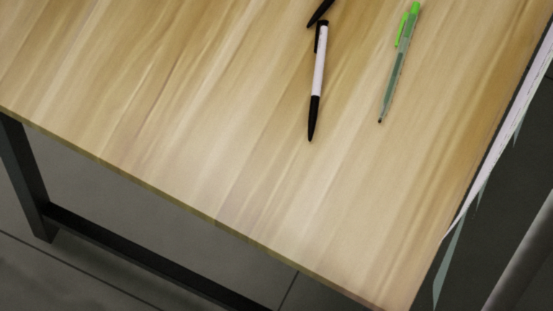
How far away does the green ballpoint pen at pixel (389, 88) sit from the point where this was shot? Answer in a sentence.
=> Its depth is about 1.85 m.
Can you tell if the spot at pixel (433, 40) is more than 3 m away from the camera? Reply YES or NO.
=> NO.
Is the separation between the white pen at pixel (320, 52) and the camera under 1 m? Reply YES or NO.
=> NO.
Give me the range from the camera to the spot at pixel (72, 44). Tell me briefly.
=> 1.87 m.
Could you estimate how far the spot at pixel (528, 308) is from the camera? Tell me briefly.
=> Around 2.54 m.
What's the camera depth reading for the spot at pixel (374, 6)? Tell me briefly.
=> 1.89 m.
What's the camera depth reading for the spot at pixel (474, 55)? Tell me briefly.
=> Roughly 1.87 m from the viewpoint.
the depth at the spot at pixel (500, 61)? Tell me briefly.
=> Roughly 1.87 m.
